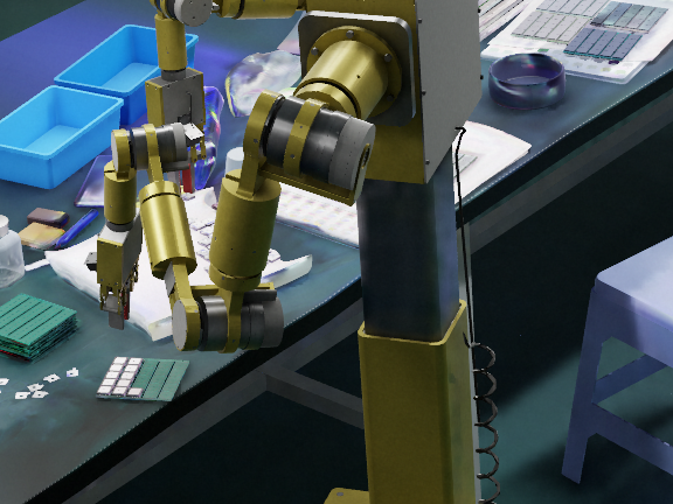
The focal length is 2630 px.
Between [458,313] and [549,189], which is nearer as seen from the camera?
[458,313]

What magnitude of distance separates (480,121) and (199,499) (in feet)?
3.152

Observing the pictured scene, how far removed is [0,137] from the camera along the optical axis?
15.541 ft

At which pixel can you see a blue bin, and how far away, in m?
[62, 140], 4.819 m

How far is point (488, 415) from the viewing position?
17.492 feet

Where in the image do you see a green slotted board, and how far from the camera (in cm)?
(115, 385), 406.0 cm

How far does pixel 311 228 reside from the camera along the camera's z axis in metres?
4.459

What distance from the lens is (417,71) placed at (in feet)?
12.182

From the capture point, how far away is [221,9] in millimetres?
4304

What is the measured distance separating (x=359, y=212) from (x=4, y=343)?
62.5 cm

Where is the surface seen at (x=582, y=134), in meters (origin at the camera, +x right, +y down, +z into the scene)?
(0.445, -0.212, 4.757)

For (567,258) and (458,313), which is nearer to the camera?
(458,313)

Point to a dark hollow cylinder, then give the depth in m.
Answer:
(536,85), 4.788 m

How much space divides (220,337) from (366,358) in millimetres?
458

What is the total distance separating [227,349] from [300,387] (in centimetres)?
144.4

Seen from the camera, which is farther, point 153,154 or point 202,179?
point 202,179

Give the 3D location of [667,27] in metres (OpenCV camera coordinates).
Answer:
(0.639, -0.434, 5.067)

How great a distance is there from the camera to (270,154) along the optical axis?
3498 millimetres

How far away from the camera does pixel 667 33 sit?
5044 millimetres

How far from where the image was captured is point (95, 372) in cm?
410.6
